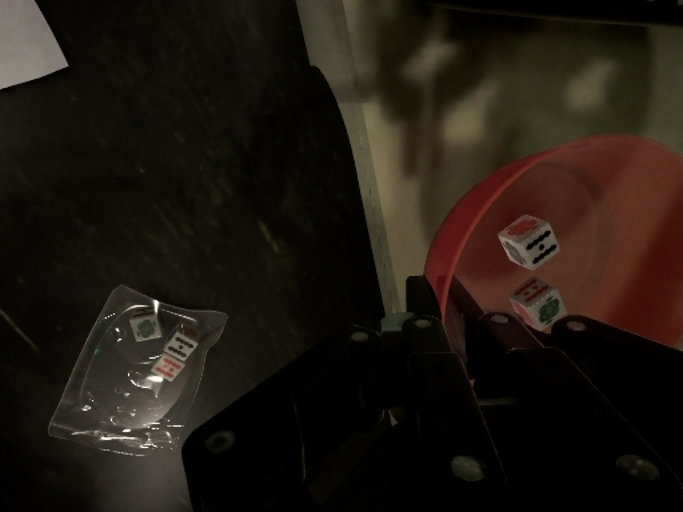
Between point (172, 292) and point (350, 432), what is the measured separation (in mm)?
199

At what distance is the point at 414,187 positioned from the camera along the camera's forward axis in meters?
0.208

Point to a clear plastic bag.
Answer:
[154, 355]

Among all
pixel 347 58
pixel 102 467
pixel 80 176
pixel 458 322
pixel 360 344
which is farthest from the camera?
pixel 102 467

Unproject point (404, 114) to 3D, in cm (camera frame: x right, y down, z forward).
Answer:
(2.8, -6.3, 19.6)

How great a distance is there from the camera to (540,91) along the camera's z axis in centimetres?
20.8

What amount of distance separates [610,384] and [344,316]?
21.1 centimetres

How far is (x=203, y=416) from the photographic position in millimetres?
314

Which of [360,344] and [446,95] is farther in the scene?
[446,95]

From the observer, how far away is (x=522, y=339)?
113 mm

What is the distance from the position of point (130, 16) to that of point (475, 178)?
7.72 inches

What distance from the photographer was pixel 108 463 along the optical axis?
30.8 centimetres

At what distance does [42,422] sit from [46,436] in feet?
0.038

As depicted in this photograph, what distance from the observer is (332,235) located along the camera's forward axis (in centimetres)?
29.6

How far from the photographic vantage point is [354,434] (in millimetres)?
118

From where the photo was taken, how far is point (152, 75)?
24.2 cm

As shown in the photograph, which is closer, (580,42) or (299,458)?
(299,458)

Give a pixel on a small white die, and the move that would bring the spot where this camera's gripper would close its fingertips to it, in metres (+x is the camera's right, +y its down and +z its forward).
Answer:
[539,307], offset (0.052, 0.006, 0.024)

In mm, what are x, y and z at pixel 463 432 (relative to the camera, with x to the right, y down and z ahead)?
(21, 31, 77)
